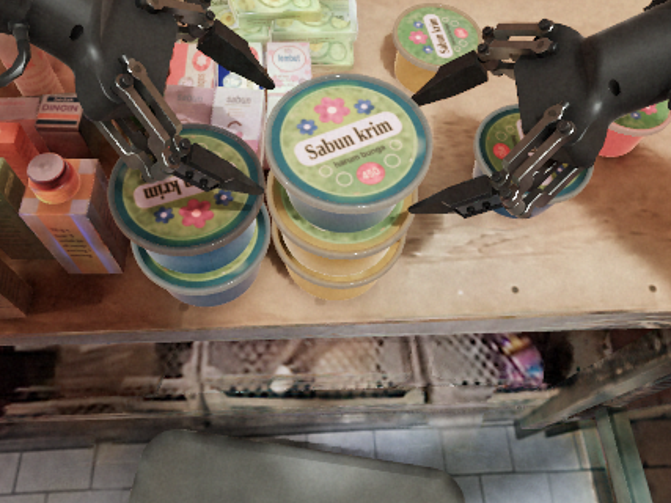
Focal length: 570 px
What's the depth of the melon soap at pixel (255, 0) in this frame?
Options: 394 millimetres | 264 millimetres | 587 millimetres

587 millimetres

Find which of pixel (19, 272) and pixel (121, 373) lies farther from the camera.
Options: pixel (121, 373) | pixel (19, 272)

pixel (121, 373)

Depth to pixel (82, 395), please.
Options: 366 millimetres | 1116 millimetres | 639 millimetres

1116 millimetres

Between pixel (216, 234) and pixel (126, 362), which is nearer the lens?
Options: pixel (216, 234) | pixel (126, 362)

pixel (216, 234)

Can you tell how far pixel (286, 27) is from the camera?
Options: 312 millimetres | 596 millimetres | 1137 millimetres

596 millimetres

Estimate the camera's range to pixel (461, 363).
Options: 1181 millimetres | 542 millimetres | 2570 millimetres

1181 millimetres

